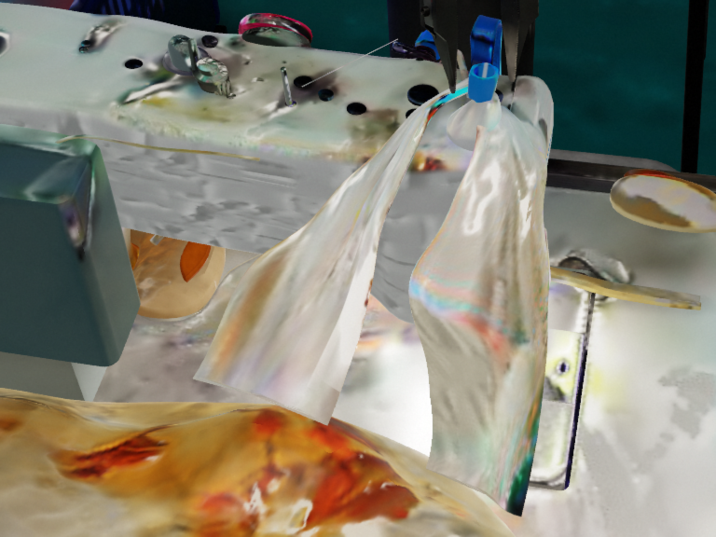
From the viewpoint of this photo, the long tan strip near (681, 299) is 91.4 cm away.
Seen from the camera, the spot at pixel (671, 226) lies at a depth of 95.6 cm.
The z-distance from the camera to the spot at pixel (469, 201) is 67.9 cm.
